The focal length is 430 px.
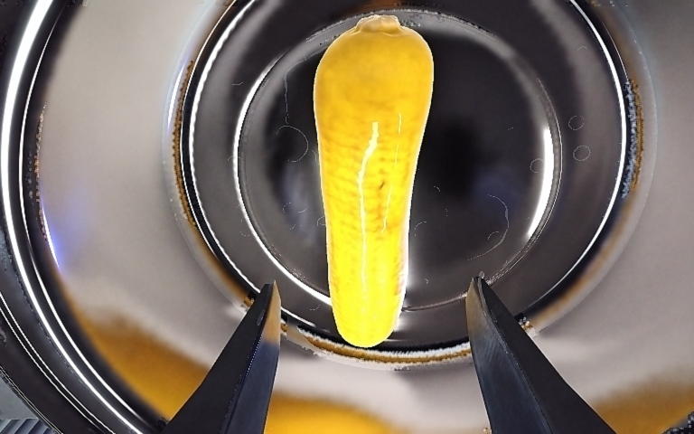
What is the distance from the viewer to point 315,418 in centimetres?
18.9

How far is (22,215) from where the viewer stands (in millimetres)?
112

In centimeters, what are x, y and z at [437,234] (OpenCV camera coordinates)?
(4.0, 0.8, 18.7)

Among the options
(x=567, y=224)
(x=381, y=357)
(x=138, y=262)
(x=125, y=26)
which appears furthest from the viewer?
(x=381, y=357)

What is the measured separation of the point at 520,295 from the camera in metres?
0.202

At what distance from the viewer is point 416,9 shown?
15.2cm

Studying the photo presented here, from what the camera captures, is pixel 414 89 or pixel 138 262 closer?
pixel 414 89

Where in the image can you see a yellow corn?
(379, 164)

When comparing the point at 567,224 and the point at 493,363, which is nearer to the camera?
the point at 493,363

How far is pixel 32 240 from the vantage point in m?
0.116

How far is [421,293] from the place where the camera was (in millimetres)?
204

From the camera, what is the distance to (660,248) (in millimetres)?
156

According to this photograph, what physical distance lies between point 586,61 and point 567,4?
22 mm

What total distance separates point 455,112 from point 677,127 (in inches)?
2.82

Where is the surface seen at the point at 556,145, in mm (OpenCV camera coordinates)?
(82, -28, 168)

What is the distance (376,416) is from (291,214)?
9.9 centimetres

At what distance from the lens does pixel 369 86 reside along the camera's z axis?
125 millimetres

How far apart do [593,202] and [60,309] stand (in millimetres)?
197
